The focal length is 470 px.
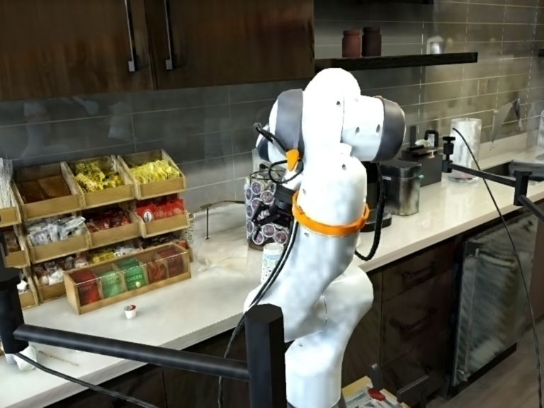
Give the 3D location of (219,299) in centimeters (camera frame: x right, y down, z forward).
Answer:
(-15.4, 28.2, 140.5)

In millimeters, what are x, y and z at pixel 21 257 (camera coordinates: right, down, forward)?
(-715, 153, 1356)

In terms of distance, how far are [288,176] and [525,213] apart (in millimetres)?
1537

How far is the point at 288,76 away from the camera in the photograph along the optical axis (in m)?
1.60

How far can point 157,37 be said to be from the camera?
1303 mm

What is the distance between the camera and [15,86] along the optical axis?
112.4 cm

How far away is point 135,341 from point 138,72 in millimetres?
712

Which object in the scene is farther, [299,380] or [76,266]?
[76,266]

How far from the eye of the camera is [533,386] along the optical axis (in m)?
2.26

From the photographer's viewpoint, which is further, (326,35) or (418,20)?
(418,20)

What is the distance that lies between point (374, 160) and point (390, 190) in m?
1.35

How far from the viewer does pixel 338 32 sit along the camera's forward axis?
213.0cm

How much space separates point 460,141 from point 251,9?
1492mm

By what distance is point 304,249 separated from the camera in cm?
75.5

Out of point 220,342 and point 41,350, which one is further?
point 220,342

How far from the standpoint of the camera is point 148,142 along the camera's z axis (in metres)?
1.70

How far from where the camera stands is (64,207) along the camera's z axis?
1.41m

